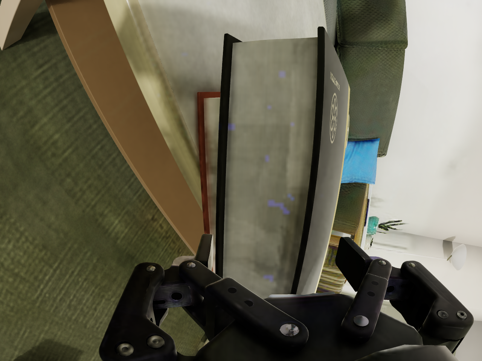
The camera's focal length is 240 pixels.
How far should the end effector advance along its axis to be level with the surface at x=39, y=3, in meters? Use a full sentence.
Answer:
The remaining forward travel before the fingers are even with the surface at x=39, y=3 is 0.07 meters.
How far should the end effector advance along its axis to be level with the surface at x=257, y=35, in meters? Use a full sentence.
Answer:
The remaining forward travel before the fingers are even with the surface at x=257, y=35 is 0.07 meters.
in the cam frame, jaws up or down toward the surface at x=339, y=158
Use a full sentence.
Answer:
The gripper, to aim squarely at the surface at x=339, y=158, must move in the image up.
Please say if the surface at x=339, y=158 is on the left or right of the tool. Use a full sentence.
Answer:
Measured against the claw, the surface at x=339, y=158 lies right.
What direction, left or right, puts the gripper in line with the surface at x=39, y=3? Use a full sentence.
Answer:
Measured against the claw, the surface at x=39, y=3 lies left.
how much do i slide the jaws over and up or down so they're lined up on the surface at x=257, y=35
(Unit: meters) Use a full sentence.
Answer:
The sideways and vertical offset from the gripper's axis to the surface at x=257, y=35 is 0.01 meters to the left and 0.17 meters up.
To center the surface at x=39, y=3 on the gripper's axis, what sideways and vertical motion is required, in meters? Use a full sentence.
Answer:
The sideways and vertical offset from the gripper's axis to the surface at x=39, y=3 is 0.30 meters to the left and 0.28 meters up.
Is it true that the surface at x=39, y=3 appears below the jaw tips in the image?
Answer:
No.
